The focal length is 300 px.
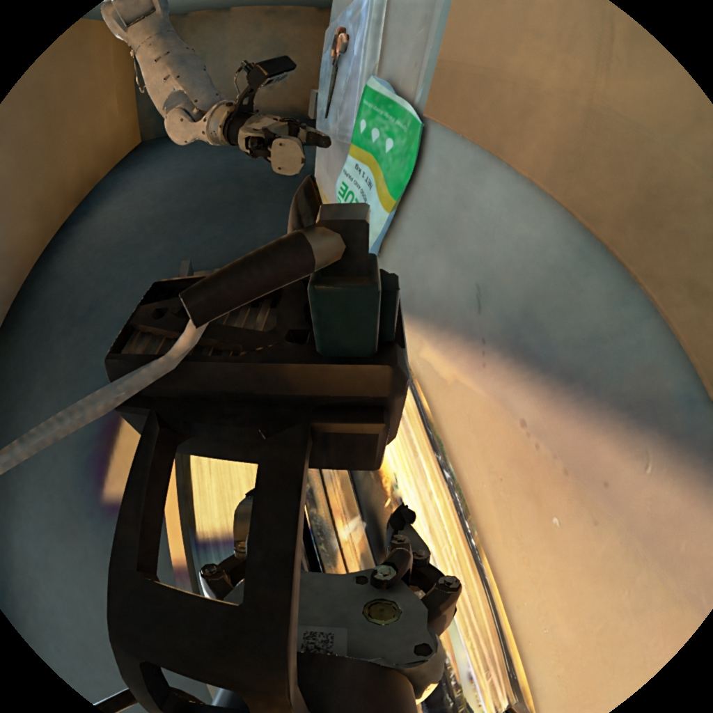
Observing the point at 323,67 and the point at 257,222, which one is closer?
the point at 323,67

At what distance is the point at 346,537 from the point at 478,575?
5.32 inches

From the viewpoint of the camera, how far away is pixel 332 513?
25.5cm

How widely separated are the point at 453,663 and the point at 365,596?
0.719 ft

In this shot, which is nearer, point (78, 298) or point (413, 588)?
point (413, 588)

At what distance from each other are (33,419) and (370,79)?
5.044 ft

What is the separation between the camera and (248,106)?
32.7 cm

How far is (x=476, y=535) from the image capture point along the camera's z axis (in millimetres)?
230

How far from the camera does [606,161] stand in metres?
0.08

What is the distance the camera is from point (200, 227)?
1512mm

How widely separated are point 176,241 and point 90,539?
151.6 cm

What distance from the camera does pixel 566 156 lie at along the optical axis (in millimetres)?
104

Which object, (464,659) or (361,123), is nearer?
(464,659)

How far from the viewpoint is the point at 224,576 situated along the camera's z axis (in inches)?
3.59

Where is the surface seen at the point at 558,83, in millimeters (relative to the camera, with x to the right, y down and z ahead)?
(107, -144, 85)

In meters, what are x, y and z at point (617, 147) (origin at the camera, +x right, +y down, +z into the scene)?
(0.117, -0.094, 0.075)

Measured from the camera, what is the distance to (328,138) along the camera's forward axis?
0.35 metres

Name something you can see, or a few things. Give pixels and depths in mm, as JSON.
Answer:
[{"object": "white green glue packet", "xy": [372, 175], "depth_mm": 312}, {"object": "scissors", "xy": [337, 42], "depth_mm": 328}]
